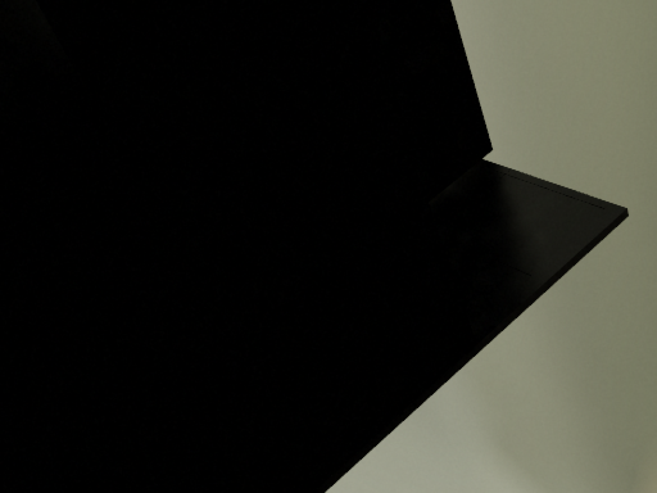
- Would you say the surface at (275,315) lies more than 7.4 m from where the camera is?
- No.
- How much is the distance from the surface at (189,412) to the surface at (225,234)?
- A string stretched from the surface at (189,412) to the surface at (225,234) would measure 0.75 m.
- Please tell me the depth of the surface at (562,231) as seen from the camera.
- From where the picture was taken, the surface at (562,231) is about 5.25 m away.
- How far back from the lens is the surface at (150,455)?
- The camera sees the surface at (150,455) at a depth of 3.80 m.
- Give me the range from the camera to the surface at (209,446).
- The surface at (209,446) sits 3.97 m from the camera.
